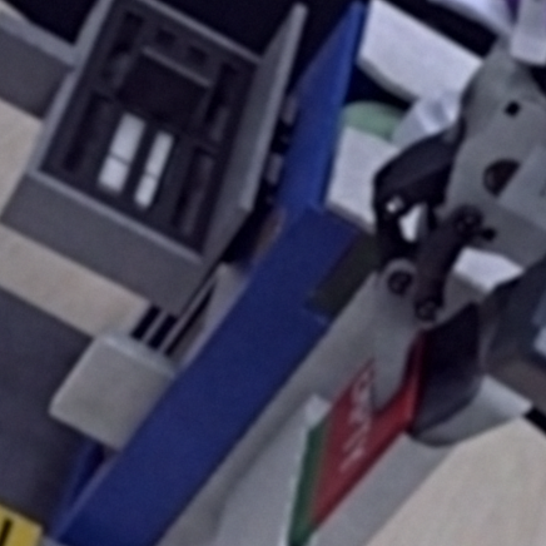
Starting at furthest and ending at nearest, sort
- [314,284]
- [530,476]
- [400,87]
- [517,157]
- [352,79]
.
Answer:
[530,476], [352,79], [400,87], [314,284], [517,157]

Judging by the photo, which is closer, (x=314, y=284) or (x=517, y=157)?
(x=517, y=157)

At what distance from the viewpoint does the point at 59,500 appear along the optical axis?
2.594 feet

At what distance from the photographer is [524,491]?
0.969 meters

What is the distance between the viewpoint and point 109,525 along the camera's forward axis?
2.413 feet

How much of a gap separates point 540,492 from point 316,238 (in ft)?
1.221

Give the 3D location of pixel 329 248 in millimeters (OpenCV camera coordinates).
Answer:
(19, -8, 646)

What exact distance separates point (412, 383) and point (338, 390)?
0.273 ft

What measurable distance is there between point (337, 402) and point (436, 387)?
6.8 centimetres

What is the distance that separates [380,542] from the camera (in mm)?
885

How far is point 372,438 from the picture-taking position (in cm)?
60.2

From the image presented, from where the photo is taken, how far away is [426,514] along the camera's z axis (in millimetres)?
917

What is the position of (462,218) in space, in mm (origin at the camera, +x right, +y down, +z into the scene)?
(54, -15, 555)

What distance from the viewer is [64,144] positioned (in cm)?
66.8

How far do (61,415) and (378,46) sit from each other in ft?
0.588

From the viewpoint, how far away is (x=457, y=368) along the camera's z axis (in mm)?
602

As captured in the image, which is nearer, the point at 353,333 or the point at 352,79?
the point at 353,333
